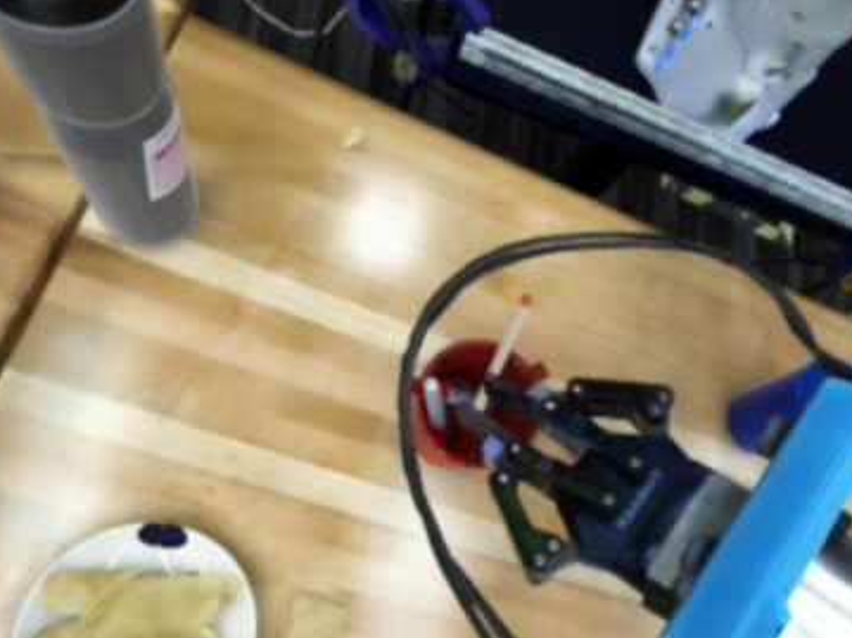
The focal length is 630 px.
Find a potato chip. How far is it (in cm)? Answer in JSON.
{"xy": [138, 598], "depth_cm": 39.7}
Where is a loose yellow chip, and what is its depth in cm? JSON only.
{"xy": [309, 617], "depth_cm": 44.1}
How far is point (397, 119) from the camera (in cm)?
54.5
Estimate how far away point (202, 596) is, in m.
0.41
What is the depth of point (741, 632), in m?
0.20
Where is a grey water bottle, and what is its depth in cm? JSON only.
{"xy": [131, 138], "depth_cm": 33.7}
